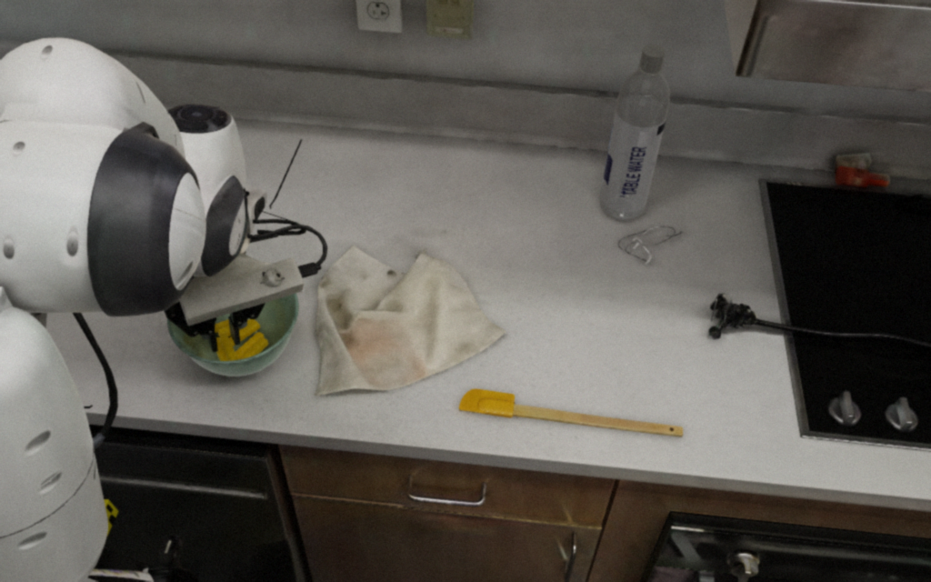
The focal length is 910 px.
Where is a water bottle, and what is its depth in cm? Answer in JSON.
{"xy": [633, 152], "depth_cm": 131.5}
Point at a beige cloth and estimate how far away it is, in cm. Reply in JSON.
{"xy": [356, 317], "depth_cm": 124.1}
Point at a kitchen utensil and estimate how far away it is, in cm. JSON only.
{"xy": [484, 401], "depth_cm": 119.1}
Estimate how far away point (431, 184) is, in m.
1.473
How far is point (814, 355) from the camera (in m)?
1.262
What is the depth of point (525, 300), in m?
1.318
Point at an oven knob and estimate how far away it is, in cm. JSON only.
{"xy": [738, 562], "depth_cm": 125.8}
